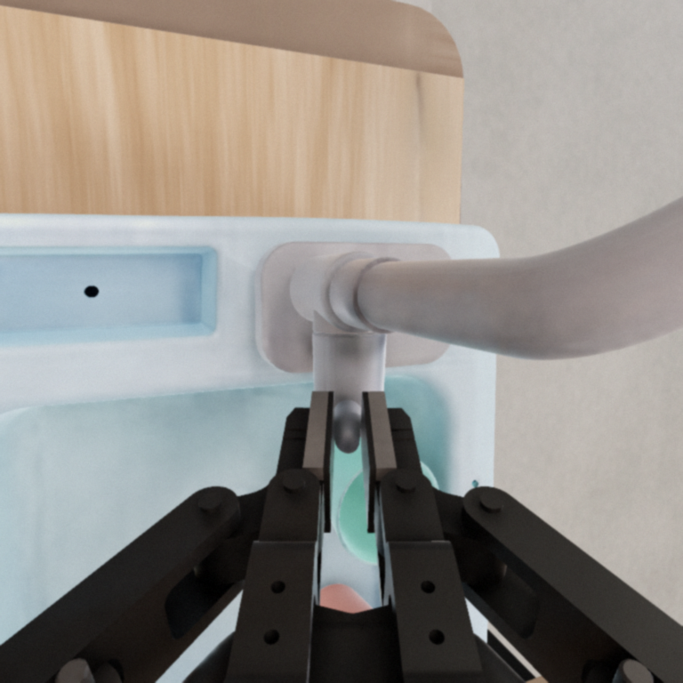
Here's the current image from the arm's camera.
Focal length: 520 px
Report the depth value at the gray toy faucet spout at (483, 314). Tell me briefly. Estimated at 96 millimetres.
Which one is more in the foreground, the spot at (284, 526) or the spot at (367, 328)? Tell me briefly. The spot at (284, 526) is nearer the lens.
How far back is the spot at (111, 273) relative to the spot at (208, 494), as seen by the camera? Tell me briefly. 109 millimetres more distance.
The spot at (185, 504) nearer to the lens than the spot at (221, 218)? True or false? True
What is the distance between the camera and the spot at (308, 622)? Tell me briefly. About 85 millimetres.
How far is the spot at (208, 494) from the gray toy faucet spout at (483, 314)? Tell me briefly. My estimate is 70 millimetres.
